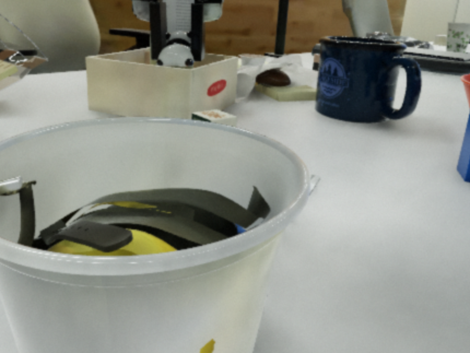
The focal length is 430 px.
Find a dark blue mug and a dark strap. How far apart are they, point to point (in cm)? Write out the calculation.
Dark blue mug: pixel (356, 78), depth ≈ 49.5 cm
Dark strap: pixel (93, 234), depth ≈ 11.4 cm
Difference in the image plane ≈ 20.2 cm
Depth difference = 49.5 − 11.4 = 38.1 cm
Distance = √(difference in the image plane² + depth difference²) = √(20.2² + 38.1²) = 43.1 cm
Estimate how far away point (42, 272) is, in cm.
10.2
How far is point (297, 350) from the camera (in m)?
0.174
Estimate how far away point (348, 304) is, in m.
0.202
